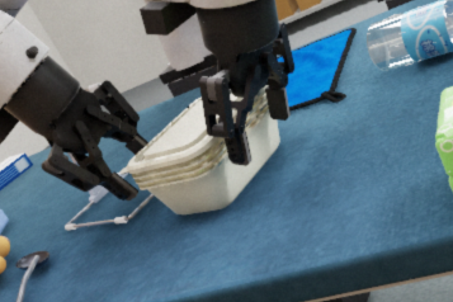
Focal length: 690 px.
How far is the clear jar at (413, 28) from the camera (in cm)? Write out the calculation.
Physical size ≈ 5.8 cm
Opposite edges: (408, 11), (422, 59)
Apparent size = √((422 − 408)² + (59 − 11)²) = 50 px
Distance = focal length × physical size / apparent size = 690 × 5.8 / 50 = 80.0 cm
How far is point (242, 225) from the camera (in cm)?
68.3
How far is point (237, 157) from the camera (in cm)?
68.8
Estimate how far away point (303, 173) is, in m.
0.72
